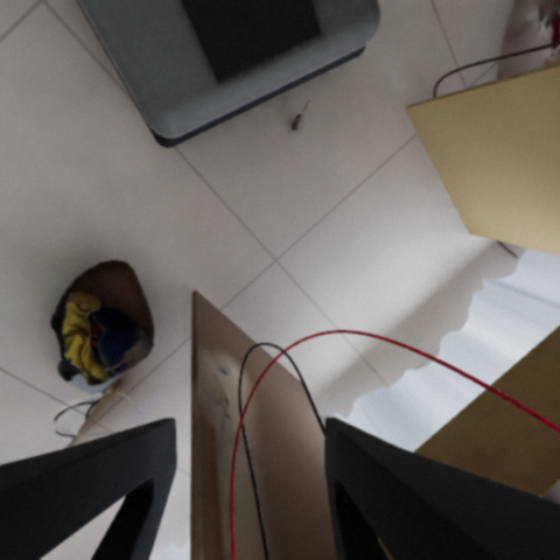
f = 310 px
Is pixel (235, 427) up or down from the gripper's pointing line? down
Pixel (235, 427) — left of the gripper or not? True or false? true
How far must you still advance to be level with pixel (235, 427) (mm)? 361
